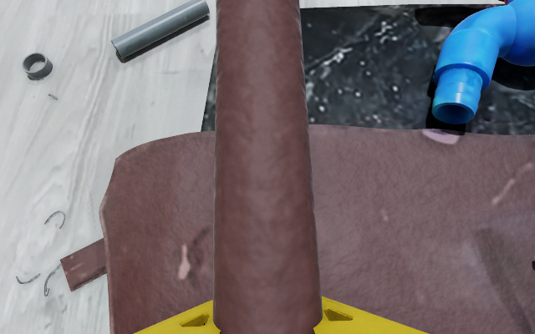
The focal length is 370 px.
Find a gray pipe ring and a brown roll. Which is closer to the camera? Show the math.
Gray pipe ring: at (38, 73), depth ≈ 50.0 cm
Brown roll: at (260, 144), depth ≈ 8.0 cm
Depths: 8.0 < 50.0
Closer: brown roll
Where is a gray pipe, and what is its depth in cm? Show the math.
Pixel: (168, 22)
Opposite edges: (116, 49), (207, 4)
Apparent span = √((207 − 116)² + (49 − 4)²) = 102 px
True span ≈ 14.2 cm
Depth = focal length × true span / apparent span = 370 × 14.2 / 102 = 51.5 cm
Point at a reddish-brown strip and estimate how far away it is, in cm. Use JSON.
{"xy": [74, 270], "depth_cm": 40.1}
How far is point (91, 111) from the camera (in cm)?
48.6
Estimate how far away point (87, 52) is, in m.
0.53
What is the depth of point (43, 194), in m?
0.44
